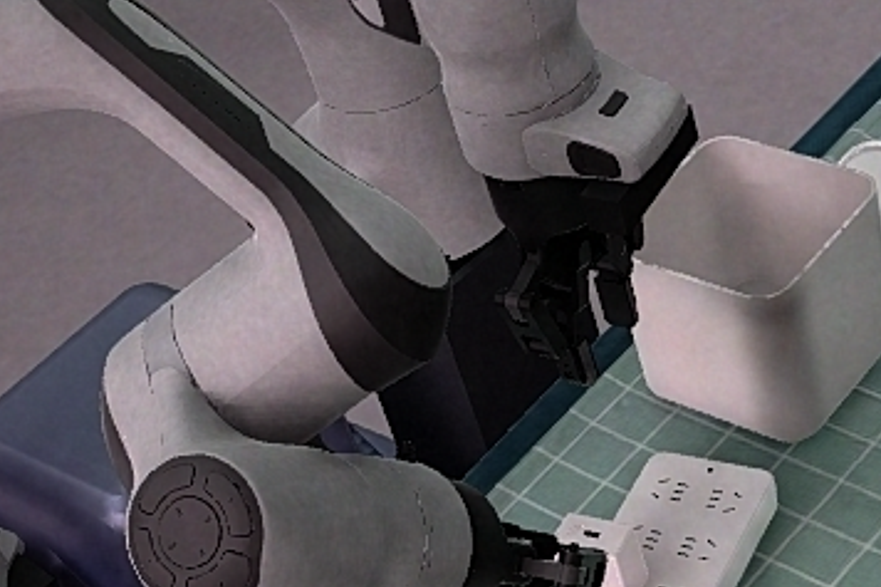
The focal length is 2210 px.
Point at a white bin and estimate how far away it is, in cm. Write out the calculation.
Position in the image: (780, 325)
Edges: (727, 420), (803, 156)
Apparent span = sqrt((803 - 727)**2 + (420 - 156)**2) = 275 px
True span ~ 18.9 cm
Distance from the camera = focal length * true span / apparent span = 2210 * 18.9 / 275 = 151.9 cm
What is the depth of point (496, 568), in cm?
116.0
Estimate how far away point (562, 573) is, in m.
1.178
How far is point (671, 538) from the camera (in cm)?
141.3
